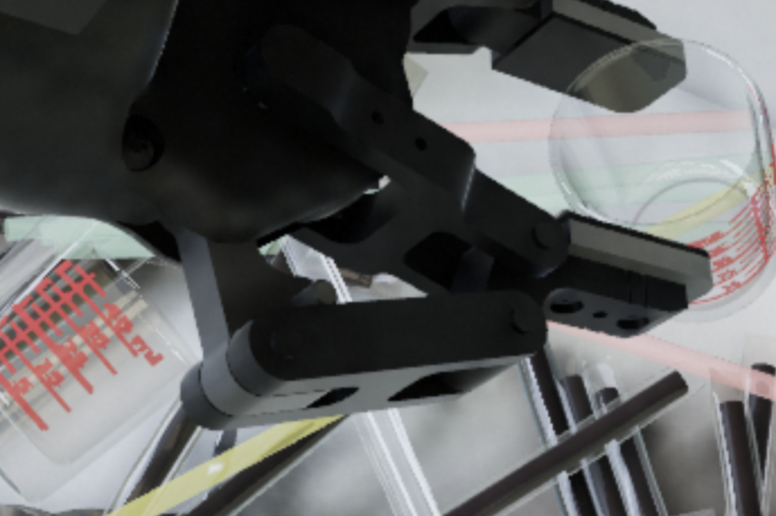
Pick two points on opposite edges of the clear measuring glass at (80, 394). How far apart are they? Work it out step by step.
True size ~ 4.2 cm
Endpoints: (7, 311), (121, 441)
Size in the image = sqrt((121 - 7)**2 + (441 - 311)**2) = 173 px
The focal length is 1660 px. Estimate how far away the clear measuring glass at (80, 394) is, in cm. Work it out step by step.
Distance from the camera = focal length * true size / size in the image = 1660 * 4.2 / 173 = 40.3 cm
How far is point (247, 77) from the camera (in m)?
0.273
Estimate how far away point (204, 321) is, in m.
0.266
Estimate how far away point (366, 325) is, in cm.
26.7
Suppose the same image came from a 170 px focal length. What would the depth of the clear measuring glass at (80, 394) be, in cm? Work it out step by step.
Distance from the camera = focal length * true size / size in the image = 170 * 4.2 / 173 = 4.1 cm
